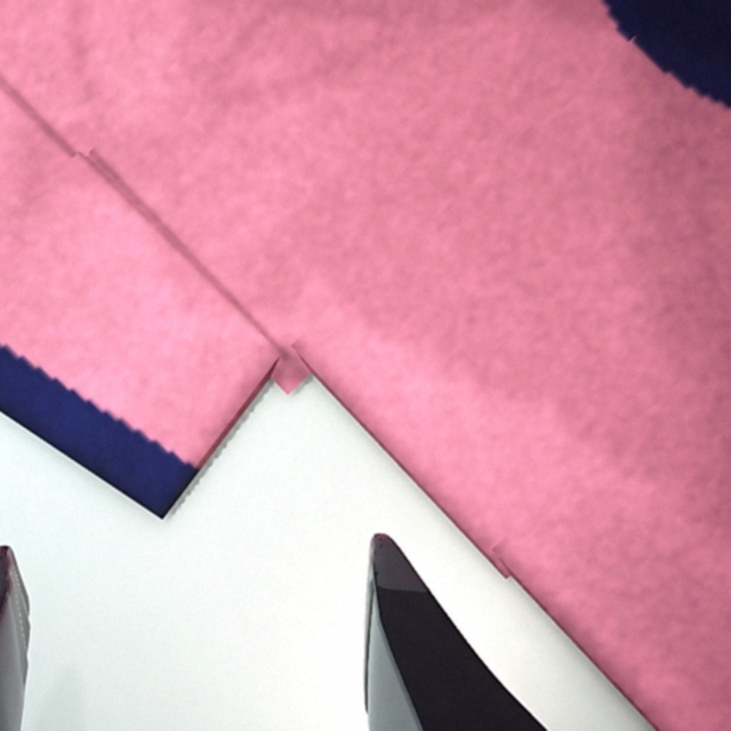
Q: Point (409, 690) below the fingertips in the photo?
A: yes
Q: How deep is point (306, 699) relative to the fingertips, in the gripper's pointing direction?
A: 9.4 centimeters
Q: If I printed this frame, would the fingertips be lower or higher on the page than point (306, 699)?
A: higher
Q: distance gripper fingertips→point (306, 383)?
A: 15.3 centimeters
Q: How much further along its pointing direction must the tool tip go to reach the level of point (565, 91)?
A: 15.4 centimeters
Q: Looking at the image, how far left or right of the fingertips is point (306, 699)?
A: 1.5 centimeters to the right
